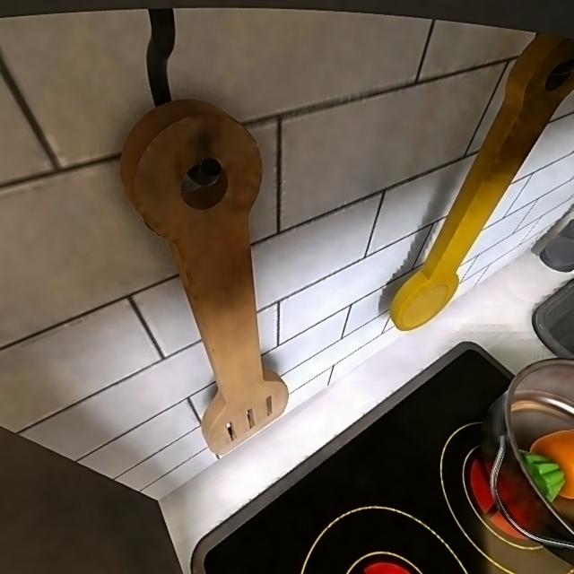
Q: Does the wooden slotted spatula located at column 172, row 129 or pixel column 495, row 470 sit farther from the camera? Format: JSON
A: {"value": "pixel column 495, row 470"}
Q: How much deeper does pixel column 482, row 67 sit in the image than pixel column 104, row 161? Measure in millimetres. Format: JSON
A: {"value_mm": 47}
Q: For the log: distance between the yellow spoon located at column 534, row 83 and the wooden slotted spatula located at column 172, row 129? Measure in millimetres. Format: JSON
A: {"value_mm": 108}
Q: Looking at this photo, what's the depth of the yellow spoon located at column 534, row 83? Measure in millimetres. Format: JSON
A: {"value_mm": 94}
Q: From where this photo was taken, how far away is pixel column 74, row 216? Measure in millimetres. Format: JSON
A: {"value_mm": 68}
